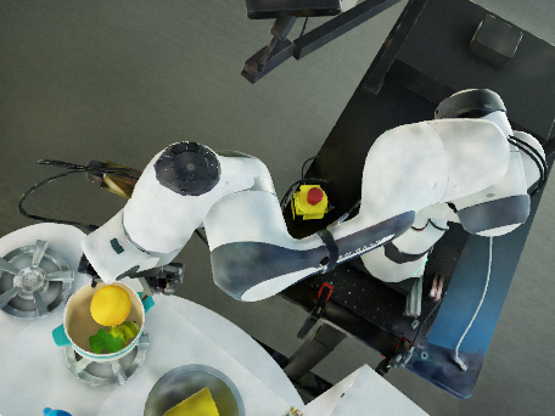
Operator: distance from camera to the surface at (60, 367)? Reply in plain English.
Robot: Around 104.6cm.
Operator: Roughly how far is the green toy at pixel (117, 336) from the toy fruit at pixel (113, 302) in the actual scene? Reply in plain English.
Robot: ~5.5cm
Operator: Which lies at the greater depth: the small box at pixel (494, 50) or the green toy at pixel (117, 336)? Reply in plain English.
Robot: The more distant is the small box.
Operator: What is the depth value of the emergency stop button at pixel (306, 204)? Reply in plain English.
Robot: Around 159.4cm.
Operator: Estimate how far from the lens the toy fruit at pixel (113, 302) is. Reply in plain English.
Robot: About 101.8cm from the camera.
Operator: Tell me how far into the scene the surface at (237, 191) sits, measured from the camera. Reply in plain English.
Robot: 75.9cm from the camera.
